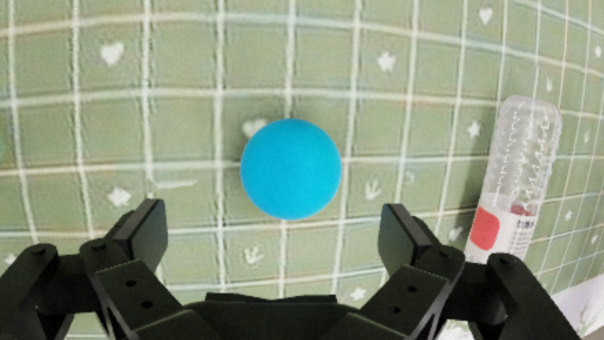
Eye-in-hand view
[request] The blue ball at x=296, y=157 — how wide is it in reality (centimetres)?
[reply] That'd be about 5.9 cm.
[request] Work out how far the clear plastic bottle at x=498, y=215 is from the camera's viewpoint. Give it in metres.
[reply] 0.276 m.
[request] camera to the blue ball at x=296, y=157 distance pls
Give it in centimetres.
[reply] Roughly 20.6 cm.
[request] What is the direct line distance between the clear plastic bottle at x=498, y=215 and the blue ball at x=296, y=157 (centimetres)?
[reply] roughly 19.2 cm
